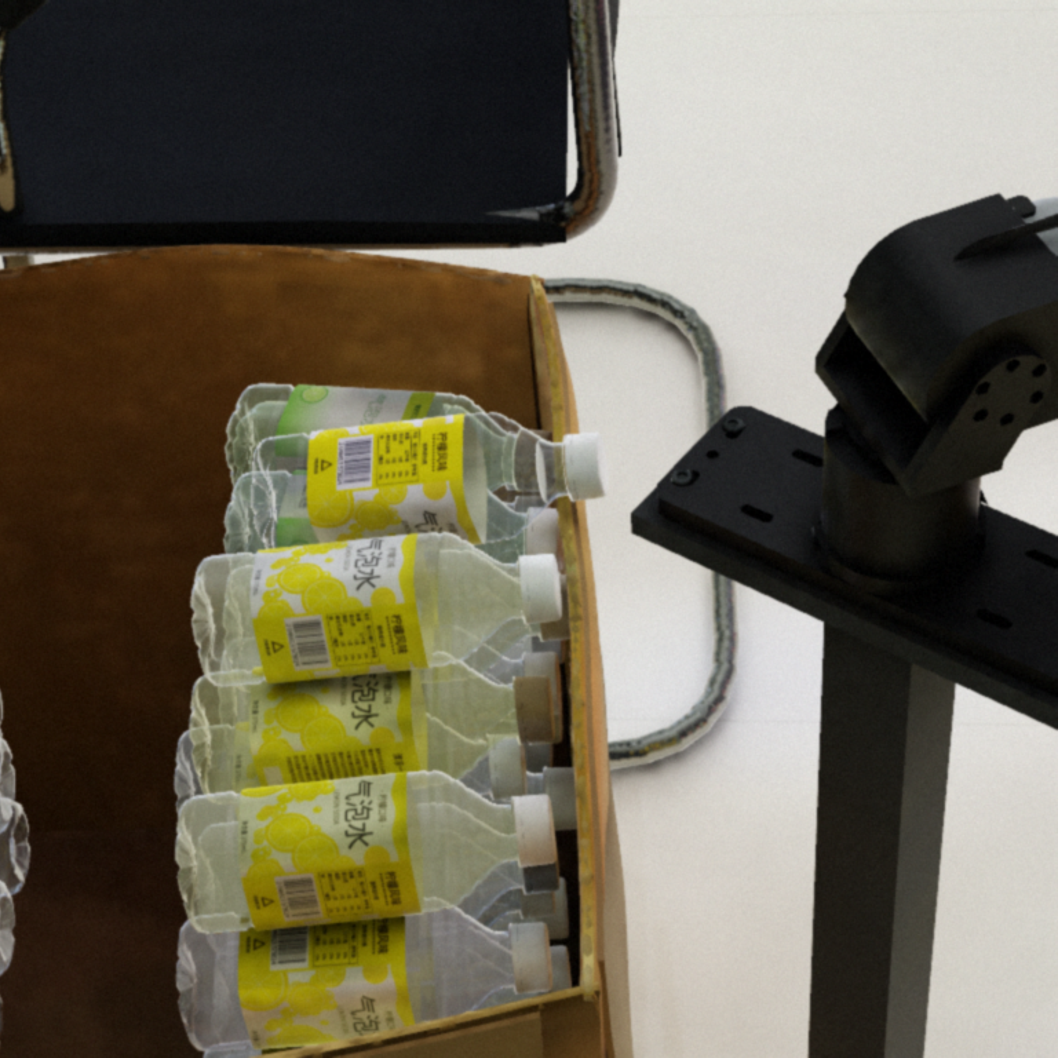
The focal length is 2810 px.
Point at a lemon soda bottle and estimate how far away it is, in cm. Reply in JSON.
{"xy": [306, 825], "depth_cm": 125.0}
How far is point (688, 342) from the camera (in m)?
2.10
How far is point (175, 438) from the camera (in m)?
1.59
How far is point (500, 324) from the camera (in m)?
1.49
